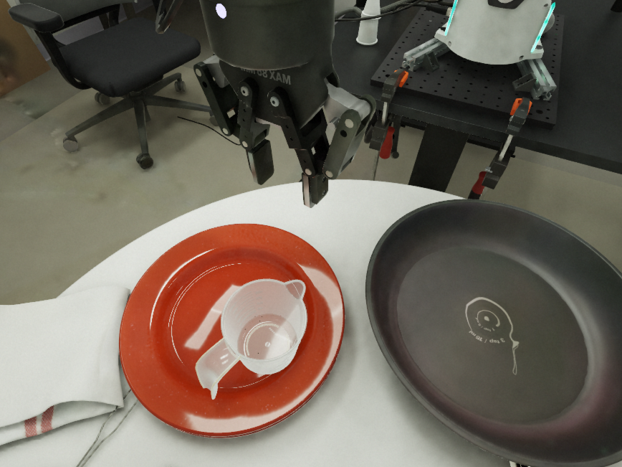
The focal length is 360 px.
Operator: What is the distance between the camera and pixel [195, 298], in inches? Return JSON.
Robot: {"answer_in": 18.1}
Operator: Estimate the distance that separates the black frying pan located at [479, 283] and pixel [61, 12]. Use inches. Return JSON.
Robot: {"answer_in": 73.3}
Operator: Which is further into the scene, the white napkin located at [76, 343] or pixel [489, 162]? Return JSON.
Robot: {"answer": "pixel [489, 162]"}
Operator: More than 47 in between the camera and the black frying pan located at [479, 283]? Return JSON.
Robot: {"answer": false}
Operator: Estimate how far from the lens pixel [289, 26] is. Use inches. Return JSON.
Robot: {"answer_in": 7.0}
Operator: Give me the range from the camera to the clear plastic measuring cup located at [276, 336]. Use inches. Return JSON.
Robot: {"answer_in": 16.9}
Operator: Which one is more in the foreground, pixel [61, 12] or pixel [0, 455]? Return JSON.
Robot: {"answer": "pixel [0, 455]"}
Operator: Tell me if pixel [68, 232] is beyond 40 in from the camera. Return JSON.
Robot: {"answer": true}
